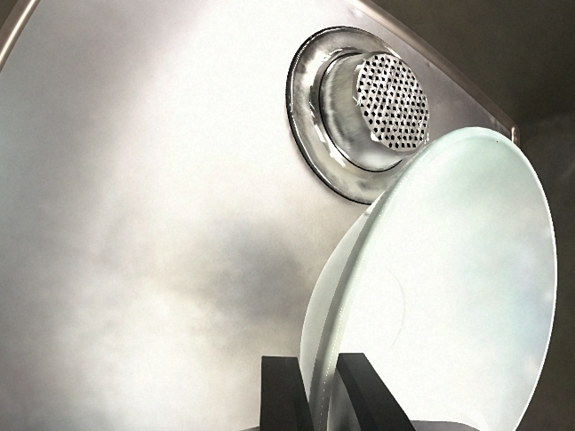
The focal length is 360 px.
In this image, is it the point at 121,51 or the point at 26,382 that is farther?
the point at 121,51

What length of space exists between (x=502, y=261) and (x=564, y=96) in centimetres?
20.7

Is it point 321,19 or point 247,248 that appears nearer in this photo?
point 247,248

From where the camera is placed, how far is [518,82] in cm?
23.2

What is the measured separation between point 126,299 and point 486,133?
148 mm

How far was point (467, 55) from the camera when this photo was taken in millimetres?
227

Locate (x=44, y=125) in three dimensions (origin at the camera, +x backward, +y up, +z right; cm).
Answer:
(-12.3, 3.8, -10.2)

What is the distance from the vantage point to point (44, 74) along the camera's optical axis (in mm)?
121

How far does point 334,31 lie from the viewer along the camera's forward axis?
195 mm

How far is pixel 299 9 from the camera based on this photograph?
7.34 inches

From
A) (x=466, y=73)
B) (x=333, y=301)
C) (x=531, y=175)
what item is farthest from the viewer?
(x=466, y=73)

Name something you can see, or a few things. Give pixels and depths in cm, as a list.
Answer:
- sink strainer [355, 99]: 17.3 cm

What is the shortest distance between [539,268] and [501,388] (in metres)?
0.053

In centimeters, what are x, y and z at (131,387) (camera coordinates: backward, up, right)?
(-13.9, -7.9, -7.1)

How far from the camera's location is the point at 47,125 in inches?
4.85

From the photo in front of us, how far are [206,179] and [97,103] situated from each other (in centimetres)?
6.2

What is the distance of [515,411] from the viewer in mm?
112

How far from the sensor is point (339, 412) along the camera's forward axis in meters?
0.053
